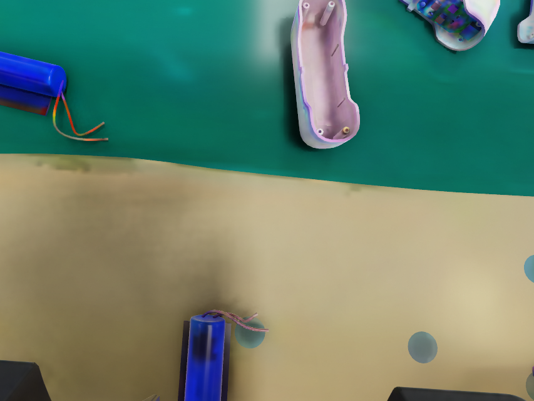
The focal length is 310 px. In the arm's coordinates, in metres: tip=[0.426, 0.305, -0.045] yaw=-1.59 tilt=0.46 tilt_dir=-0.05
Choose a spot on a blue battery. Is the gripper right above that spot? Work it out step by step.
Blue battery: at (215, 336)
Where the gripper would land: (207, 392)
Gap right in the picture: about 0.002 m
Gap up in the picture: about 0.026 m
Picture right, in the arm's axes = (cos(yaw), sin(yaw)) = (cos(-1.59), sin(-1.59)) = (-0.019, -1.000)
Picture up, in the arm's axes = (-sin(yaw), cos(yaw)) = (1.000, -0.019)
Move = gap right * picture right + gap up * picture up = 0.002 * (-0.019, -1.000) + 0.026 * (1.000, -0.019) = (0.026, -0.002) m
Goal = tip + move = (0.426, 0.305) + (0.026, -0.002) = (0.452, 0.303) m
Length of the move = sqrt(0.026^2 + (-0.002)^2) = 0.026 m
Lined up (within 0.02 m)? 0.026 >= 0.02, so no
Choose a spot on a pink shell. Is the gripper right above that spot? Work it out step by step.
Pink shell: at (315, 37)
Where the gripper would land: (207, 392)
Gap right in the picture: about 0.055 m
Gap up in the picture: about 0.210 m
Picture right, in the arm's axes = (cos(yaw), sin(yaw)) = (cos(-1.59), sin(-1.59)) = (-0.019, -1.000)
Picture up, in the arm's axes = (-sin(yaw), cos(yaw)) = (1.000, -0.019)
Move = gap right * picture right + gap up * picture up = 0.055 * (-0.019, -1.000) + 0.210 * (1.000, -0.019) = (0.209, -0.059) m
Goal = tip + move = (0.426, 0.305) + (0.209, -0.059) = (0.635, 0.246) m
Length of the move = sqrt(0.209^2 + (-0.059)^2) = 0.217 m
Lined up (within 0.02 m)? 0.217 >= 0.02, so no
